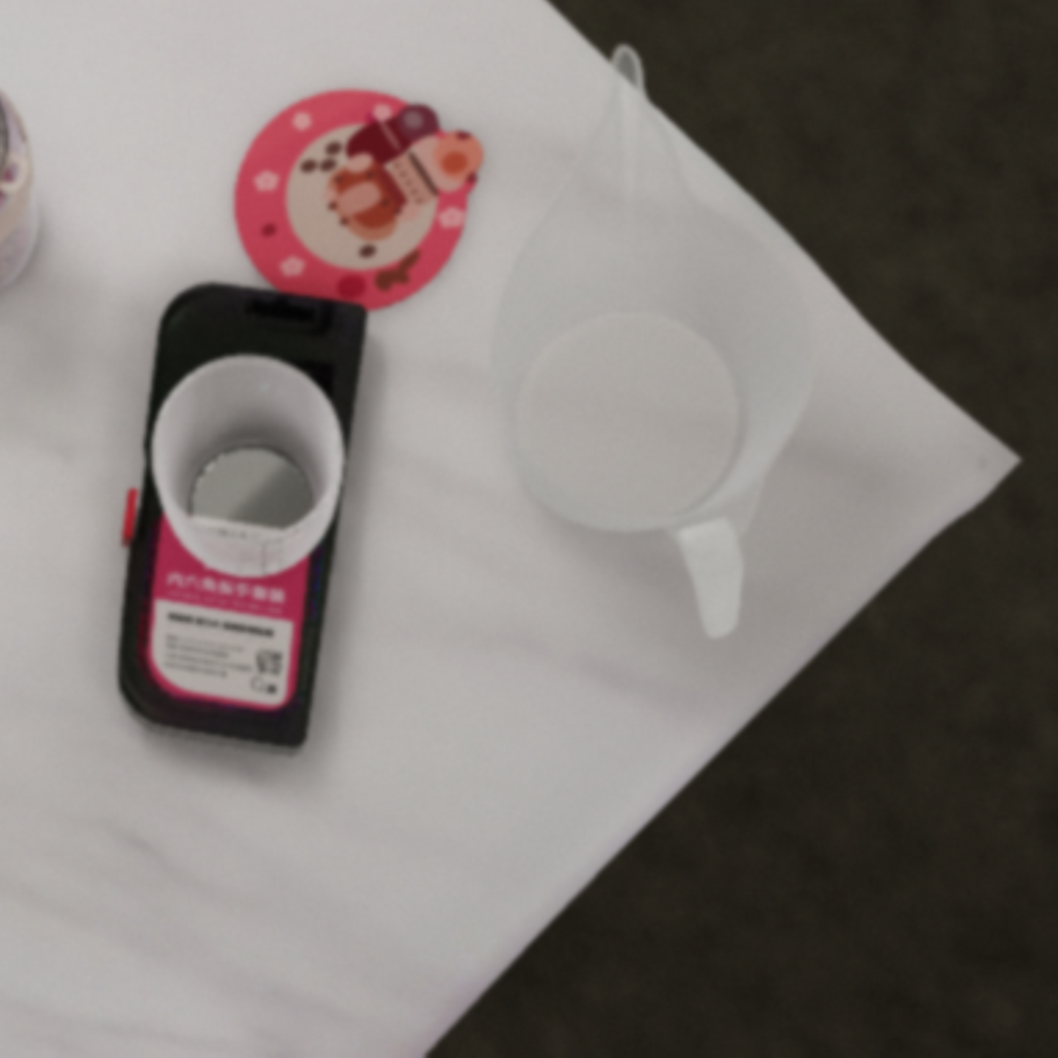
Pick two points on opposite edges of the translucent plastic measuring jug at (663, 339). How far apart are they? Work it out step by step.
Actual span: about 15.2 cm
Edge pixels: (500, 286), (811, 387)
Span in the image = sqrt((811 - 500)^2 + (387 - 286)^2) = 327 px
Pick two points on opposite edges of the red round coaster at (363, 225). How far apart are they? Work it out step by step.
Actual span: about 11.3 cm
Edge pixels: (240, 166), (461, 229)
Span in the image = sqrt((461 - 240)^2 + (229 - 166)^2) = 230 px
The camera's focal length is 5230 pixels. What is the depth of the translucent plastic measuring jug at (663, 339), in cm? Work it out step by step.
Distance from the camera = focal length * actual span / span in the image = 5230 * 15.2 / 327 = 243.1 cm
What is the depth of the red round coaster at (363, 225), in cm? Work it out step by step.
Distance from the camera = focal length * actual span / span in the image = 5230 * 11.3 / 230 = 257.0 cm
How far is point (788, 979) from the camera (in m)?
3.198
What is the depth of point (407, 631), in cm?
253.8
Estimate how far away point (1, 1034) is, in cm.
249.7
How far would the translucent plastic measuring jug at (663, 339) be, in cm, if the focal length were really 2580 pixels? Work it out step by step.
Distance from the camera = focal length * actual span / span in the image = 2580 * 15.2 / 327 = 119.9 cm
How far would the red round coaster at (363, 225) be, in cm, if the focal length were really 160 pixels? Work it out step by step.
Distance from the camera = focal length * actual span / span in the image = 160 * 11.3 / 230 = 7.9 cm
